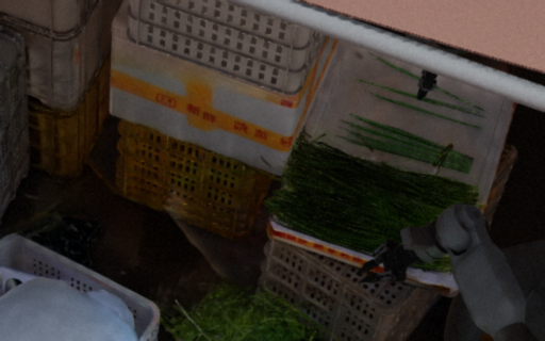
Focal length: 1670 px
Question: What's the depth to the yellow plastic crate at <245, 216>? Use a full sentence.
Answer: Relative to the camera, the yellow plastic crate at <245, 216> sits at a depth of 4.1 metres.

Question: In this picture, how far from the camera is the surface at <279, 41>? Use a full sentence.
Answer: The distance from the camera to the surface at <279, 41> is 3.4 metres.

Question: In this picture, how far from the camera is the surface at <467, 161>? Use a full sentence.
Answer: Seen from the camera, the surface at <467, 161> lies at a depth of 3.9 metres.

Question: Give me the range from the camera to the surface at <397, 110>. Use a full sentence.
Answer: The camera sees the surface at <397, 110> at a depth of 4.0 metres.

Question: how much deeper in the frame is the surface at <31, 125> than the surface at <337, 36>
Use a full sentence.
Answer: Subtracting the depth of the surface at <337, 36> from that of the surface at <31, 125> gives 2.0 metres.

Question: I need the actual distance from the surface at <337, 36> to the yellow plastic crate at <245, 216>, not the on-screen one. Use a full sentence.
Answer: Taking depth into account, the surface at <337, 36> and the yellow plastic crate at <245, 216> are 2.1 metres apart.

